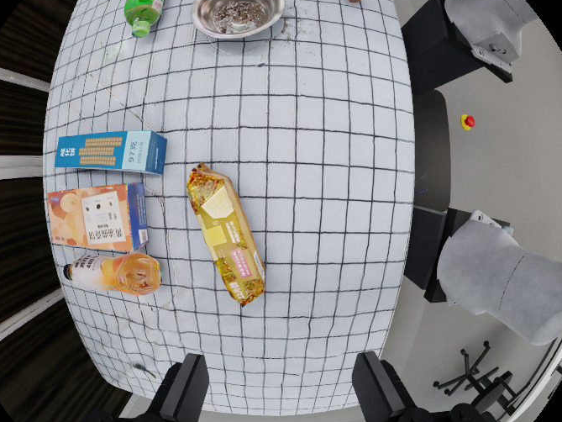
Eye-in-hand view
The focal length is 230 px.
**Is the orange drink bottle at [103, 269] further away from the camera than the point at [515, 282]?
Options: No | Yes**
Yes

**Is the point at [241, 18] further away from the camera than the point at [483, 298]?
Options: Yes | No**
Yes

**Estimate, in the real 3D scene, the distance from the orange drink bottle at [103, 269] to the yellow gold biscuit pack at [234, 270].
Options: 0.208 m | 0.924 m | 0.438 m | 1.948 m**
0.208 m

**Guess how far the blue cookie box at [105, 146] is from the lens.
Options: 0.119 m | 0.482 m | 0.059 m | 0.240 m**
0.240 m

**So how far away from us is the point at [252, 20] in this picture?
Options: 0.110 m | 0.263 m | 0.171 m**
0.263 m

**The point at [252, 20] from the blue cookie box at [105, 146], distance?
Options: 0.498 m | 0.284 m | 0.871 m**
0.284 m

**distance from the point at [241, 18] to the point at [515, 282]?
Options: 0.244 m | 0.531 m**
0.531 m

